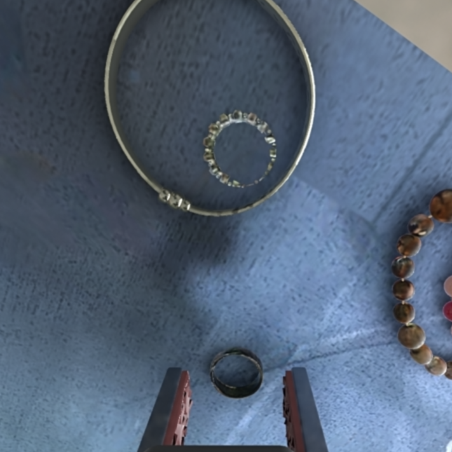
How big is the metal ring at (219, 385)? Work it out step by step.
Physical size ≈ 2.1 cm
Edge pixels: (209, 373), (263, 373)
Size in pixels = 263 − 209 = 54 px
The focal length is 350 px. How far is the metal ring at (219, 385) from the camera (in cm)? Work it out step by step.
Distance = focal length × physical size / size in pixels = 350 × 2.1 / 54 = 13.6 cm
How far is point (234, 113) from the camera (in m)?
0.102
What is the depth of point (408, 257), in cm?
12.0
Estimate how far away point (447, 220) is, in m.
0.108
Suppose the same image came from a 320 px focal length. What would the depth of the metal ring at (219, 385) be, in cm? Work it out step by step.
Distance = focal length × physical size / size in pixels = 320 × 2.1 / 54 = 12.4 cm
